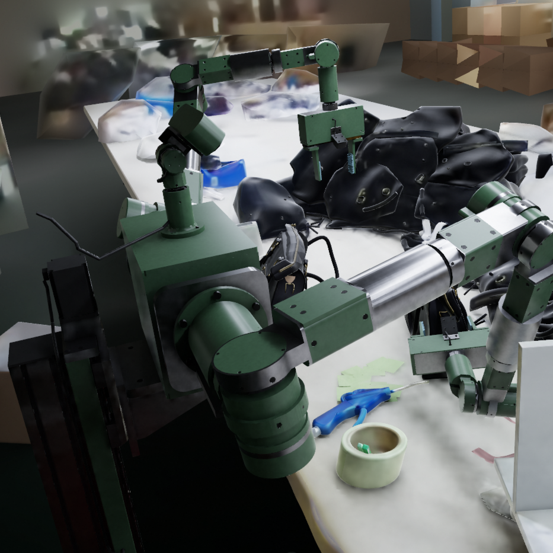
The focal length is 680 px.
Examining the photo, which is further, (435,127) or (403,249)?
(435,127)

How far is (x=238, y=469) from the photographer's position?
93.04 inches

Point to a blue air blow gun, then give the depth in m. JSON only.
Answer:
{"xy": [354, 402], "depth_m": 1.308}

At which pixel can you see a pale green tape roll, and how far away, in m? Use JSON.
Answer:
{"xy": [387, 466], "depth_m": 1.093}

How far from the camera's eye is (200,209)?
45.01 inches

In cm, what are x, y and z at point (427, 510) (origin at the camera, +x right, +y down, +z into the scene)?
(23.3, 36.0, 105.5)

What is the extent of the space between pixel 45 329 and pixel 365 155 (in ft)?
4.89

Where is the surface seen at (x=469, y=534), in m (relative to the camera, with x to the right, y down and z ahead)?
(0.282, 0.378, 1.000)

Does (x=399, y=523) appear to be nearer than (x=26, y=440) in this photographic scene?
Yes

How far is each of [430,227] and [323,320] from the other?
4.592 ft

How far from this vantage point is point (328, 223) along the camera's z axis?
91.86 inches

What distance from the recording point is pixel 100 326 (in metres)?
1.02

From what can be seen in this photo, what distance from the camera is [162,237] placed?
1027 millimetres

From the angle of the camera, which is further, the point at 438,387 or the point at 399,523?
the point at 438,387

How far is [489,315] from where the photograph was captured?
61.91 inches

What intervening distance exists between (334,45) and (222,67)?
0.26m

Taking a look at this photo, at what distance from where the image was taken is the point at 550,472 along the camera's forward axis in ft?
2.92

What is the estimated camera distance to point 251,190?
2.35 m

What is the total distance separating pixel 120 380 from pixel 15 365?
151 mm
